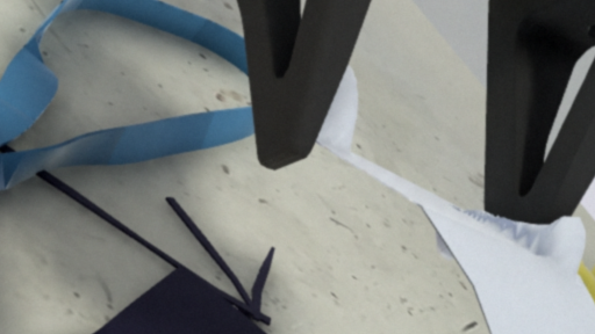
### Quick sanity check: the spot at pixel (493, 326) more than 10 centimetres out from the camera?
yep

### From the camera's point of view, is the spot at pixel (279, 103) more than 50 centimetres away?
nope

### What distance separates the spot at pixel (245, 20) from the spot at pixel (501, 225) in cm? Tell me briefly.
Just about 6.1 centimetres.

### what depth is the spot at pixel (245, 20) at
Give it in cm. Tell me briefly.
34.5 centimetres from the camera.

